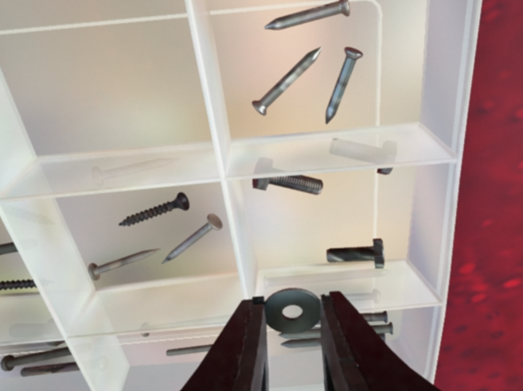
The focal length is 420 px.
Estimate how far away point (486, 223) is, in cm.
15.1
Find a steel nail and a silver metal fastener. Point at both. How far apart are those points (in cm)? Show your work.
Steel nail: pixel (341, 79), depth: about 11.7 cm
Silver metal fastener: pixel (273, 25), depth: about 11.0 cm
Offset across the image: about 2.2 cm
Depth offset = 11.7 - 11.0 = 0.7 cm
Straight-line distance = sqrt(offset across the image^2 + depth offset^2) = sqrt(2.2^2 + 0.7^2) = 2.3 cm
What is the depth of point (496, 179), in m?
0.142
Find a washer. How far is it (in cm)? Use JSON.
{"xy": [307, 321], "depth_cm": 9.9}
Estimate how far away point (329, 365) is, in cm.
7.9
